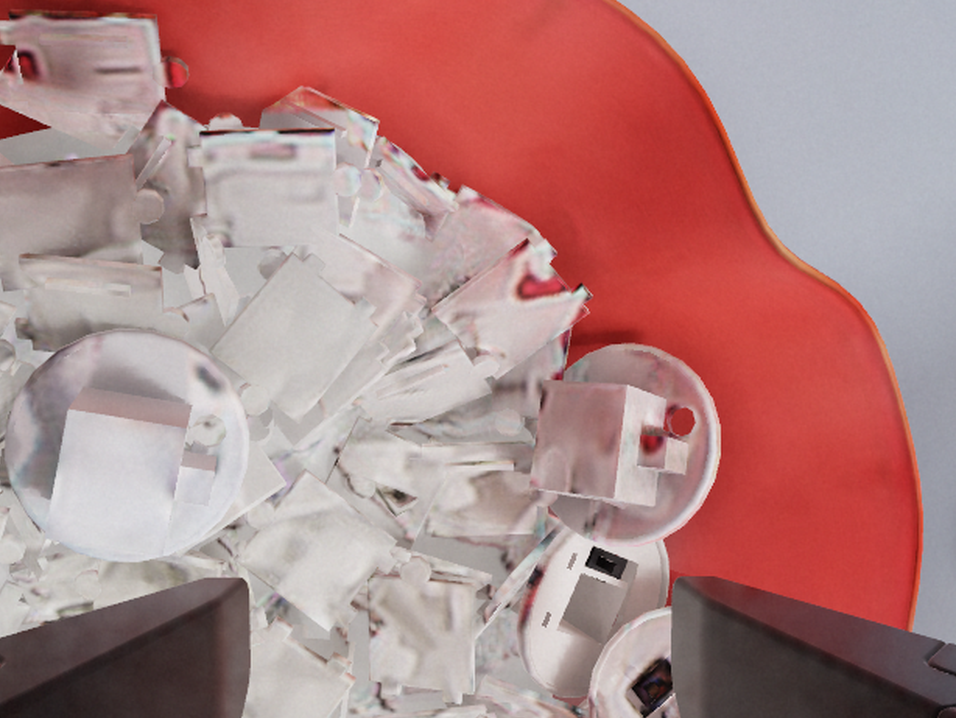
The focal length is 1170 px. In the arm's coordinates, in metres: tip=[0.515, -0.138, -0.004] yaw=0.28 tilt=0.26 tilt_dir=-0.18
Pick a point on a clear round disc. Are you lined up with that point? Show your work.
Clear round disc: at (66, 460)
Going straight down, the gripper lands at: (346, 411)
Error right in the image ~ -0.040 m
Error up in the image ~ 0.006 m, after correcting for the viewing angle (in raw pixels, the point is below the landing spot)
Image right, in the arm's axes = (cos(yaw), sin(yaw)) = (cos(0.28), sin(0.28)) = (0.961, 0.276)
Image up, in the arm's axes = (-sin(yaw), cos(yaw)) = (-0.276, 0.961)
Move = error right * image right + error up * image up = -0.040 * (0.961, 0.276) + 0.006 * (-0.276, 0.961) = (-0.040, -0.005) m
New position = tip + move = (0.515, -0.138) + (-0.040, -0.005) = (0.475, -0.143) m
Distance to move = sqrt((-0.040)**2 + (-0.005)**2) = 0.040 m
Lined up (within 0.02 m)? 0.040 >= 0.02, so no
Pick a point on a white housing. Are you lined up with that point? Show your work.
White housing: at (642, 471)
Going straight down, the gripper lands at: (346, 411)
Error right in the image ~ 0.043 m
Error up in the image ~ -0.007 m
Image right, in the arm's axes = (cos(yaw), sin(yaw)) = (cos(0.28), sin(0.28)) = (0.961, 0.276)
Image up, in the arm's axes = (-sin(yaw), cos(yaw)) = (-0.276, 0.961)
Move = error right * image right + error up * image up = 0.043 * (0.961, 0.276) + (-0.007) * (-0.276, 0.961) = (0.043, 0.005) m
New position = tip + move = (0.515, -0.138) + (0.043, 0.005) = (0.558, -0.133) m
Distance to move = sqrt(0.043**2 + 0.005**2) = 0.043 m
Lined up (within 0.02 m)? 0.043 >= 0.02, so no
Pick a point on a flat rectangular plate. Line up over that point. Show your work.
Flat rectangular plate: at (56, 223)
Going straight down, the gripper lands at: (346, 411)
Error right in the image ~ -0.040 m
Error up in the image ~ 0.034 m
Image right, in the arm's axes = (cos(yaw), sin(yaw)) = (cos(0.28), sin(0.28)) = (0.961, 0.276)
Image up, in the arm's axes = (-sin(yaw), cos(yaw)) = (-0.276, 0.961)
Move = error right * image right + error up * image up = -0.040 * (0.961, 0.276) + 0.034 * (-0.276, 0.961) = (-0.048, 0.022) m
New position = tip + move = (0.515, -0.138) + (-0.048, 0.022) = (0.467, -0.116) m
Distance to move = sqrt((-0.048)**2 + 0.022**2) = 0.053 m
Lined up before moving (within 0.02 m)? 0.053 >= 0.02, so no
